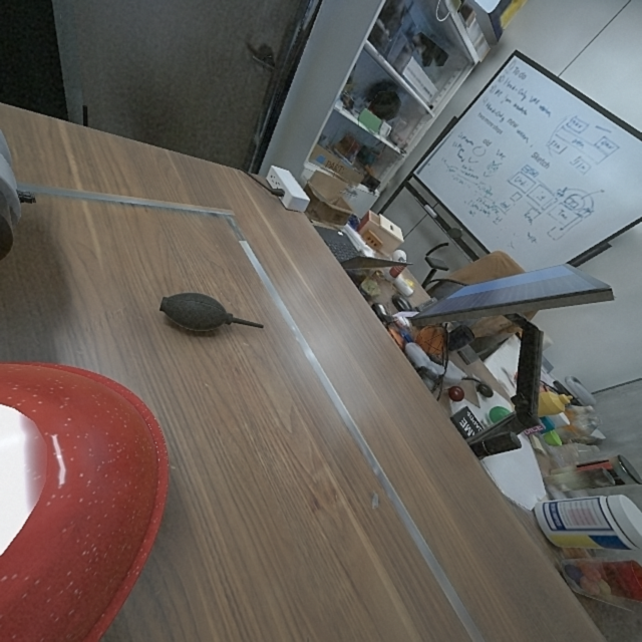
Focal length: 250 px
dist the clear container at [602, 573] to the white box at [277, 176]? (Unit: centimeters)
132.0 centimetres.
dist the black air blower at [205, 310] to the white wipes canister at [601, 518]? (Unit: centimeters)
104.1 centimetres.
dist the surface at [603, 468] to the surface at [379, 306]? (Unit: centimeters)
84.6 centimetres.
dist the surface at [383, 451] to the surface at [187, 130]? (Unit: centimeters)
197.6 centimetres.
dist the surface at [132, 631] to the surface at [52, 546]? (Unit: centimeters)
20.3 centimetres.
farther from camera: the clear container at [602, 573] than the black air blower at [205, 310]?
Yes.
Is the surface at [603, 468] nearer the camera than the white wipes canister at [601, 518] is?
No.
